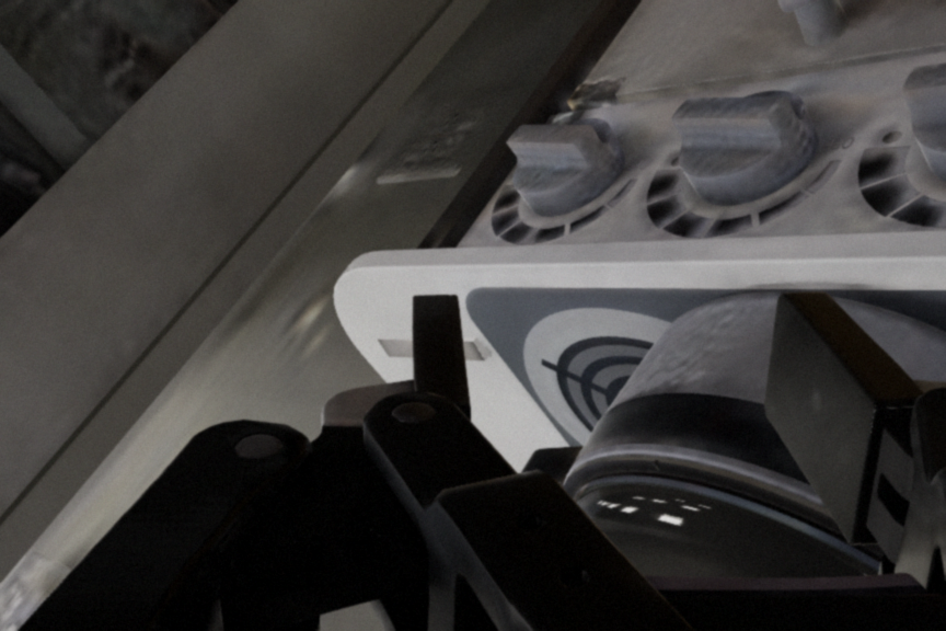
### Is the spot at pixel column 919, row 55 leftwards compared to the claw?
[1] No [2] Yes
[1]

### Approach-axis distance from fingertips to the hob knob seen at column 549, row 170, please.
[1] 208 millimeters [2] 46 millimeters [3] 98 millimeters [4] 440 millimeters
[1]

### Determine the lateral and vertical displacement of the end effector required to align it with the spot at pixel column 911, row 348 in the gripper's frame.
[1] left by 84 millimeters, up by 29 millimeters [2] right by 84 millimeters, up by 29 millimeters [3] left by 84 millimeters, down by 29 millimeters [4] right by 84 millimeters, down by 29 millimeters
[4]

### What's the range from the camera to the spot at pixel column 911, row 348?
[1] 239 millimeters [2] 380 millimeters
[1]

